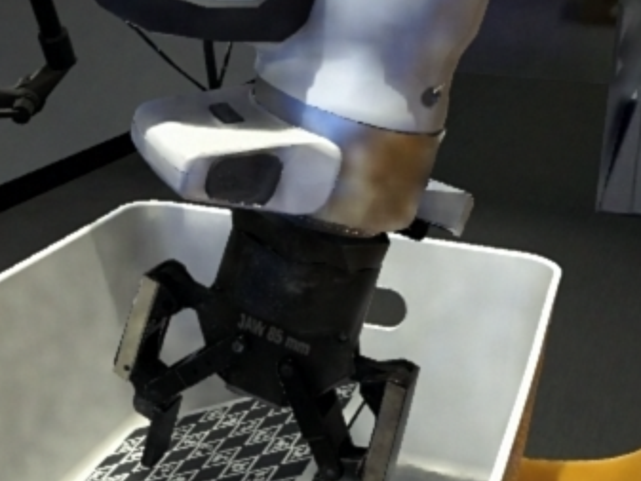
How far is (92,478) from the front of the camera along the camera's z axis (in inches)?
26.69

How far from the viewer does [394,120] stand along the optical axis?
45.4 cm

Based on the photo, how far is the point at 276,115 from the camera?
18.17 inches

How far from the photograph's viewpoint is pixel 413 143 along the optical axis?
0.464 metres

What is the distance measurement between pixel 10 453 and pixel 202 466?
4.29 inches

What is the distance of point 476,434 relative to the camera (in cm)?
71.6

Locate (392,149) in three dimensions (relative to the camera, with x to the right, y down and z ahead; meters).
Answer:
(0.030, -0.038, 0.459)

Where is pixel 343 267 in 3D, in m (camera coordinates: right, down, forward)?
(0.010, 0.012, 0.485)

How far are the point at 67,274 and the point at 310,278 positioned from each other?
0.761 ft

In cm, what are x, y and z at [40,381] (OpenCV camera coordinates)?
(-16.5, 8.3, 64.4)

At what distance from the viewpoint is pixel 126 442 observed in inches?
28.57

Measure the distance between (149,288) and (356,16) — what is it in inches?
6.88

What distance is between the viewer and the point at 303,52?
45.1cm

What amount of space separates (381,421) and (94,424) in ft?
0.883

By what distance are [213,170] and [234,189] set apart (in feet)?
0.045

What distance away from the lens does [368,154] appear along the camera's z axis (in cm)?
45.6

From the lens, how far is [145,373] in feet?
1.807

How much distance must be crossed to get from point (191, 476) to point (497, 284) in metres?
0.226
